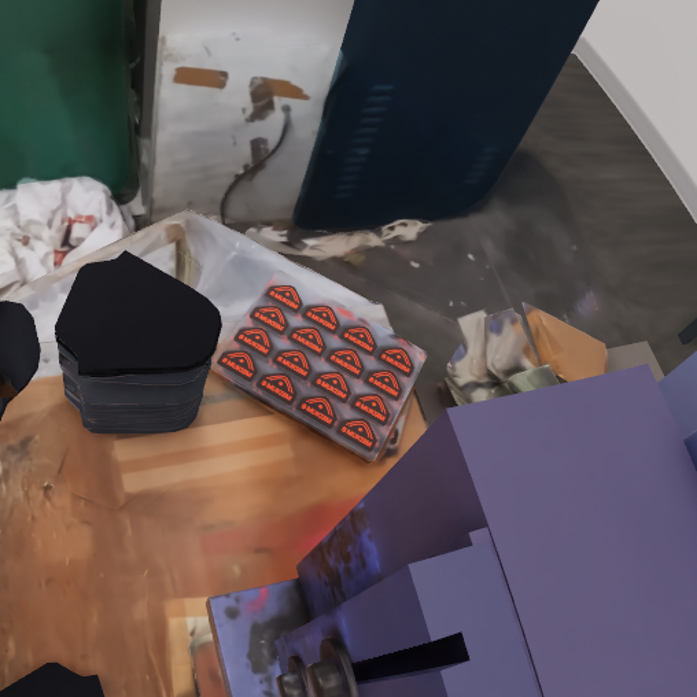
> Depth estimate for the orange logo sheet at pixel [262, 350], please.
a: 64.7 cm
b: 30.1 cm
a
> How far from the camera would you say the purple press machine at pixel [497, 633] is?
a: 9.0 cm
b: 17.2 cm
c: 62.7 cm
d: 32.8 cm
b
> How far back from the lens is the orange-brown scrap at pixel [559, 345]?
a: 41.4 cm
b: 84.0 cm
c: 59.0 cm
b
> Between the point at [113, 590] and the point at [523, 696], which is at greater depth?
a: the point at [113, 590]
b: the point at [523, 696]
a
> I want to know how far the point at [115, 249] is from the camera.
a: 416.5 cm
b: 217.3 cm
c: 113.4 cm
c
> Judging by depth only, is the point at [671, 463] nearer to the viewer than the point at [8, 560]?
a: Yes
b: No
a
